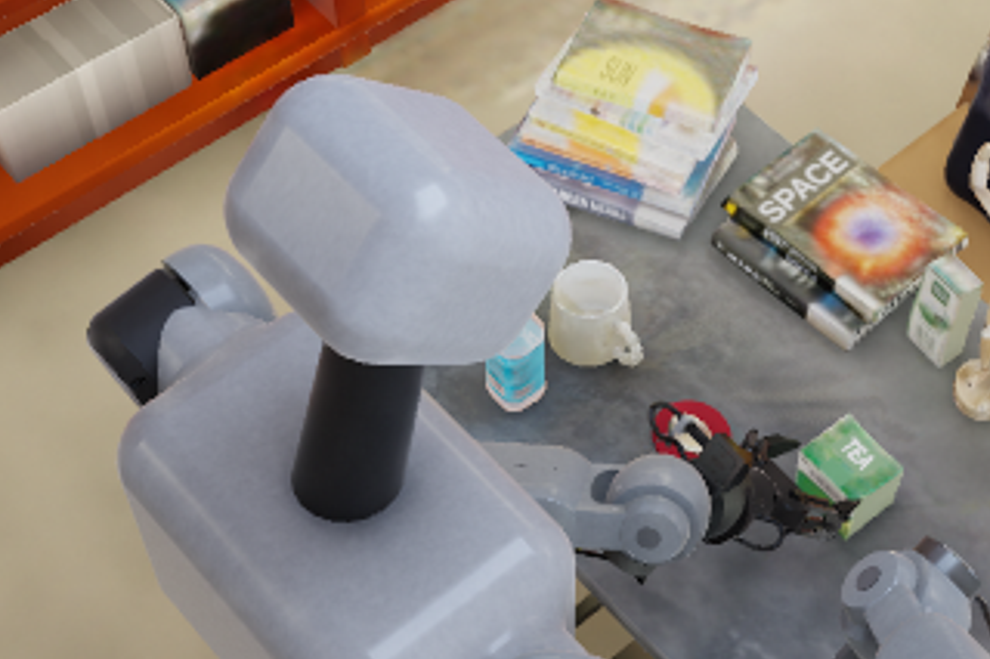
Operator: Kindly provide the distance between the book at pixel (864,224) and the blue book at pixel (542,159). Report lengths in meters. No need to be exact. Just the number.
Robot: 0.4
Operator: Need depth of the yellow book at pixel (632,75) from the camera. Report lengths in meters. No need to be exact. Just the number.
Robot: 2.1
